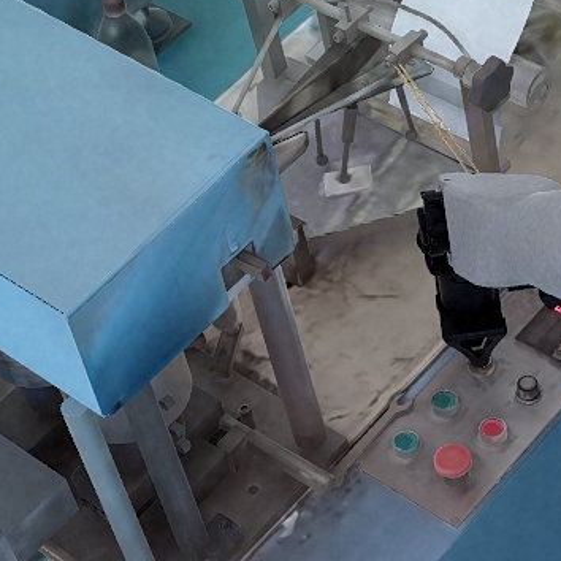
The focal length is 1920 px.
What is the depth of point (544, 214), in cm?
170.3
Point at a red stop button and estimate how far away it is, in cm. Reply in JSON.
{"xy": [455, 463], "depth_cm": 198.5}
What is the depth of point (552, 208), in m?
1.700
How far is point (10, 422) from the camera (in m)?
2.072
